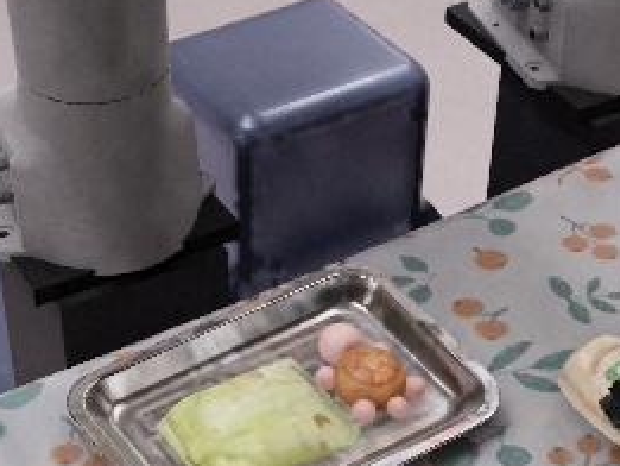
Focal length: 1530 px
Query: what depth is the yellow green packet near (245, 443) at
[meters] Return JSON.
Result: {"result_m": 0.994}
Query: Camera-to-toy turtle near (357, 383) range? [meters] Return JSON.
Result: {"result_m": 1.025}
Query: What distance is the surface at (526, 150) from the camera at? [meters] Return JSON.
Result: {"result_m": 1.436}
